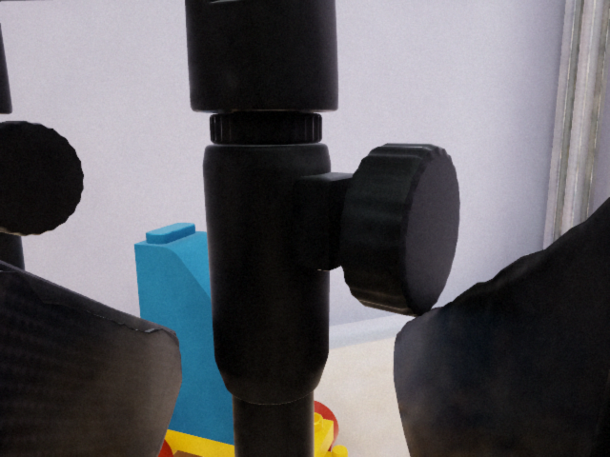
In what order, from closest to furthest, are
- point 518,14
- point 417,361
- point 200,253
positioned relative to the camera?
1. point 417,361
2. point 200,253
3. point 518,14

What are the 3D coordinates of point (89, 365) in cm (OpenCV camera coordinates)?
(-2.6, 1.6, 5.6)

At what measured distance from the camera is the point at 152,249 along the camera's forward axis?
0.20 m

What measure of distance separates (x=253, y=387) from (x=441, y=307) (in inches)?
1.19

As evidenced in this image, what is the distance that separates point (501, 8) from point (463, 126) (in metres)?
0.10

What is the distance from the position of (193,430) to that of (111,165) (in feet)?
0.61

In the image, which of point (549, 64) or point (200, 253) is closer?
point (200, 253)

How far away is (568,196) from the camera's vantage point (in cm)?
44.0

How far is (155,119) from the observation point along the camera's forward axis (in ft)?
1.06

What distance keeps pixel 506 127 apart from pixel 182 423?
0.37 meters

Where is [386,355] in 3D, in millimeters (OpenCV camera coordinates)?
(60, 93, 349)

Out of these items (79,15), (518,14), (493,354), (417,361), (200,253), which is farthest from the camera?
(518,14)

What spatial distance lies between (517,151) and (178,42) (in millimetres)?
315

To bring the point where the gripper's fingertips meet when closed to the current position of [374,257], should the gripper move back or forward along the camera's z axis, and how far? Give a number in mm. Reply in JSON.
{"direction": "back", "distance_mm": 40}

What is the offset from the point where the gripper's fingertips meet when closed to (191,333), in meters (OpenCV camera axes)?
(-0.045, 0.026, 0.108)

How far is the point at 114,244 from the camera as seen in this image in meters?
0.33

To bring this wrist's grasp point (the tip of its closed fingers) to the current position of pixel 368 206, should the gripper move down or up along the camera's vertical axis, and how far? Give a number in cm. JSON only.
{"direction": "up", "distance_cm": 2.1}

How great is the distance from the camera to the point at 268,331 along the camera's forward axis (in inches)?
2.72

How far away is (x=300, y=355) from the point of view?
2.81 inches

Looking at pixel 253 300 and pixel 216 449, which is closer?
pixel 253 300

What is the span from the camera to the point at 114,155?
1.040 ft

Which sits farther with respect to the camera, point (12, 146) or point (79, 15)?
point (79, 15)

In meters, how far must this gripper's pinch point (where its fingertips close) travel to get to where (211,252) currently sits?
0.03

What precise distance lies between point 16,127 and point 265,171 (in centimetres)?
5.4

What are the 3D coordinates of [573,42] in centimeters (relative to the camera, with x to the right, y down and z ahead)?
(23.9, -16.6, 42.5)

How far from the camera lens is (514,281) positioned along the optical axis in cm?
4.4

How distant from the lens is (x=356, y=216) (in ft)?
0.18
